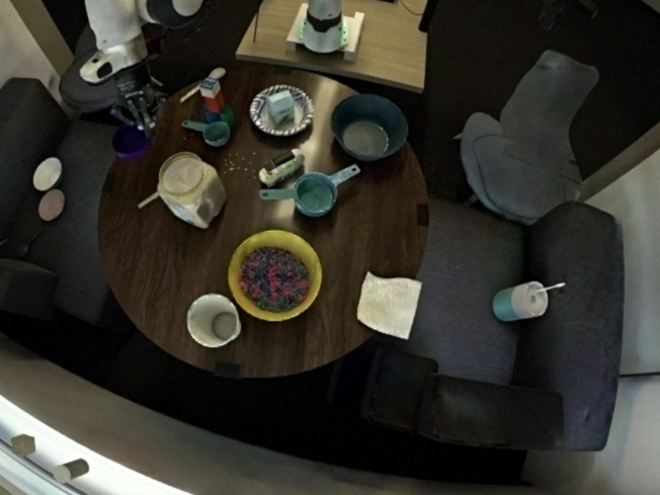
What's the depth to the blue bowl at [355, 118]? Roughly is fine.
Somewhere near 87 cm.
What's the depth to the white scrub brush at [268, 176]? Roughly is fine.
Somewhere near 78 cm.
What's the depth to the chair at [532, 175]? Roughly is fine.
Somewhere near 163 cm.
